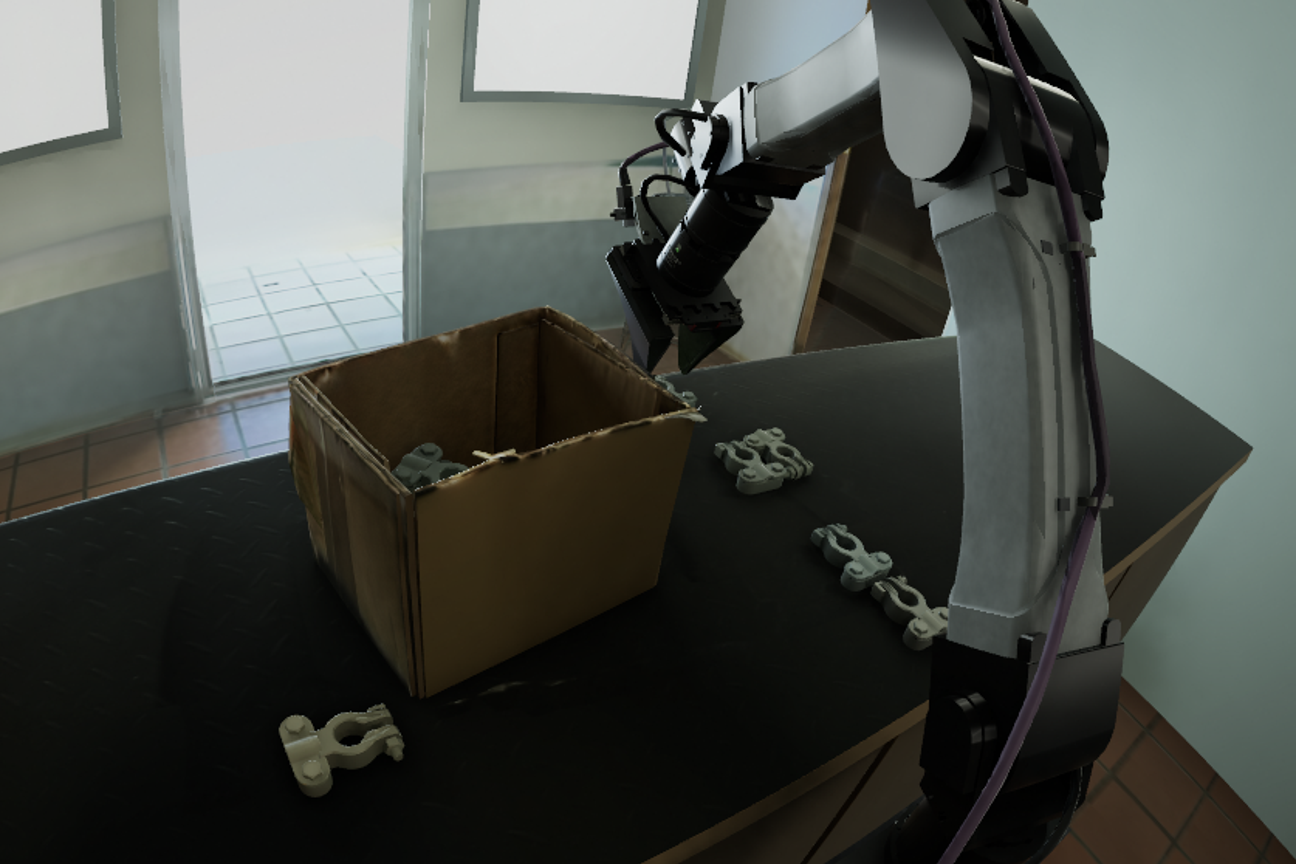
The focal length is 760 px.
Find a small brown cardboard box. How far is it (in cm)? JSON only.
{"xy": [474, 561], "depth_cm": 38.6}
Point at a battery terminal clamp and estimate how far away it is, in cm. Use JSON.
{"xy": [315, 747], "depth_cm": 36.9}
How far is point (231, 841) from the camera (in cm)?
33.6
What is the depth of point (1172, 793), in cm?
152.5
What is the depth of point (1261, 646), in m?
1.42
